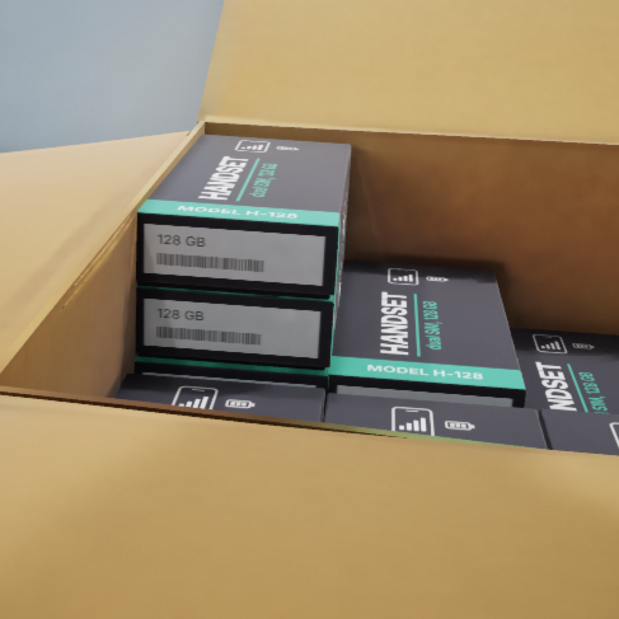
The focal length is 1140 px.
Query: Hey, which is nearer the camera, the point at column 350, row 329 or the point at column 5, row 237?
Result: the point at column 5, row 237
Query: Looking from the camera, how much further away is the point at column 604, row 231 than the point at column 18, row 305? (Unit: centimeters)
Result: 32.5 centimetres
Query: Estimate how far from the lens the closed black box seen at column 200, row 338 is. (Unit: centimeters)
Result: 60.2 centimetres
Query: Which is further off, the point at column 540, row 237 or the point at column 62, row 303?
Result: the point at column 540, row 237
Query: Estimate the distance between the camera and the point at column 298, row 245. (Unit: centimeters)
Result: 57.9 centimetres
